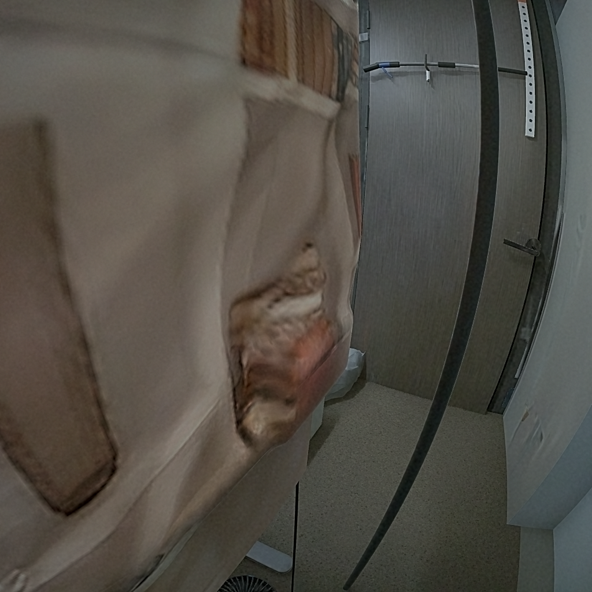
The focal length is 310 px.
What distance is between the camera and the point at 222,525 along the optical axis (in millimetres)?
228

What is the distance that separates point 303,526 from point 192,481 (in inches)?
38.98

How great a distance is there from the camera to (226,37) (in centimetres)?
12.7

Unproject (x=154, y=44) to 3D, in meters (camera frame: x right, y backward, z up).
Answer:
(-0.068, -0.099, 0.120)

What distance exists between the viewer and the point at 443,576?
2.048 feet

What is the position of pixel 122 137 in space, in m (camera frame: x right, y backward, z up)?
(-0.072, -0.101, 0.066)

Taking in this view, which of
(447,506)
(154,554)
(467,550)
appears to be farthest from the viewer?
(447,506)

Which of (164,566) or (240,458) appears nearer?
(164,566)

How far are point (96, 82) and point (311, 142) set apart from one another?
0.642ft

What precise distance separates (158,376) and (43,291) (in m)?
0.08

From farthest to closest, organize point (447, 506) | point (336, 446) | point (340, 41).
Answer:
point (336, 446) → point (447, 506) → point (340, 41)

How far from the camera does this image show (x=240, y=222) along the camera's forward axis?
18.5cm

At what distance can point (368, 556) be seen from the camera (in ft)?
1.69

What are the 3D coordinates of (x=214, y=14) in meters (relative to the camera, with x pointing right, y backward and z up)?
(-0.045, -0.113, 0.156)

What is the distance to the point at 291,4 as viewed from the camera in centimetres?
16.6

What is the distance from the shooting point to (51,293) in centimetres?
8.5

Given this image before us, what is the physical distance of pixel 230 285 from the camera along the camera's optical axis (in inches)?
8.06

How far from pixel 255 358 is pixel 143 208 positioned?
0.527ft

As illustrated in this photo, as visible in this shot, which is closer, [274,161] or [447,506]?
[274,161]

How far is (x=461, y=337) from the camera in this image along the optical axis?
12.42 inches

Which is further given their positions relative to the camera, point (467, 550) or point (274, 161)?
point (467, 550)

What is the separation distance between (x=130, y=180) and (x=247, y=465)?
228mm

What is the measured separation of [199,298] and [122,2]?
163 mm
